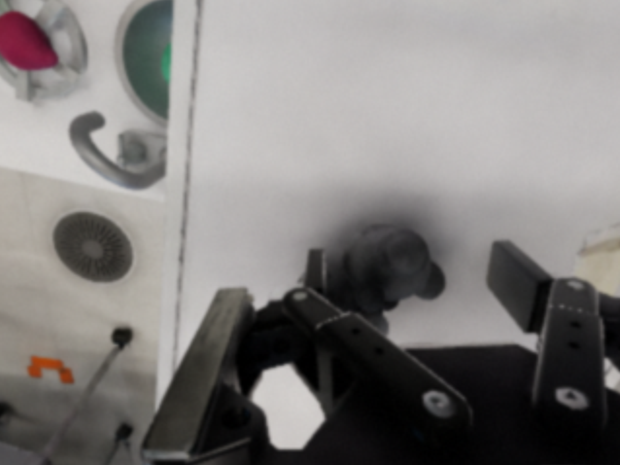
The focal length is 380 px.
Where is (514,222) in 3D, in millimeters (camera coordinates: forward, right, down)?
(178, 95, -4)

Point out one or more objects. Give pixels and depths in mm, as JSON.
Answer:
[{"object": "plush toy", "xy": [14, 28], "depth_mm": 453}, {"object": "grey faucet spout", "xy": [80, 143], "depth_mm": 396}]

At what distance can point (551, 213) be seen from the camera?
6.92 inches

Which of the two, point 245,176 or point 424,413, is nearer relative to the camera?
point 424,413

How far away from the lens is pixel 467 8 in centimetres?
14.9

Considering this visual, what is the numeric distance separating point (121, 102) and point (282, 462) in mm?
569

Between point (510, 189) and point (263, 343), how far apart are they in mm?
130

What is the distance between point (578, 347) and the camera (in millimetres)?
86

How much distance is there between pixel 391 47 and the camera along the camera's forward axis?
15.4cm

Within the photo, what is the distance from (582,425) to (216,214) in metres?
0.156

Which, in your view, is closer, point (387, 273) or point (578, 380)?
point (578, 380)

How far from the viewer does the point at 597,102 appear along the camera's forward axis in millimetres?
158

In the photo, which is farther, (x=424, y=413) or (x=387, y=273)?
(x=387, y=273)

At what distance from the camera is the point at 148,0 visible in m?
0.489

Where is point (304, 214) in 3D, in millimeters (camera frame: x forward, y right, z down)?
(181, -3, -7)

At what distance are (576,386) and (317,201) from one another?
0.124 m

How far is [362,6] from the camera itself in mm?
150

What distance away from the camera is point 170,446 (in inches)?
2.64
